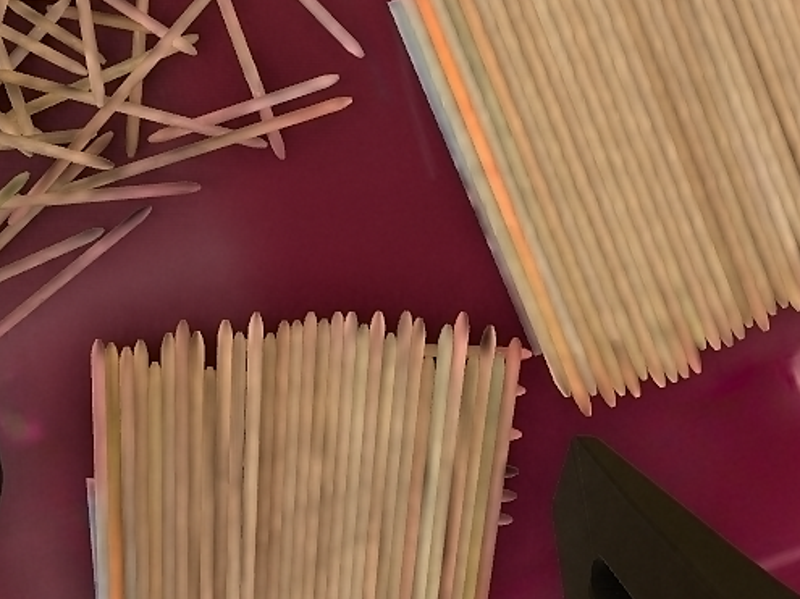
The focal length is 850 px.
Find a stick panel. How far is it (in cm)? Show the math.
Position in the image: (348, 556)
Edge pixels: (90, 537), (497, 525)
Span in pixels = √((497 − 90)² + (537 − 525)²) = 407 px
Actual span ≈ 5.9 cm
Distance from the camera = focal length × actual span ÷ span in pixels = 850 × 5.9 ÷ 407 = 12.3 cm
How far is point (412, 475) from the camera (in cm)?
12.3
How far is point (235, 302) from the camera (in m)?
0.125
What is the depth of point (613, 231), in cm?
12.1
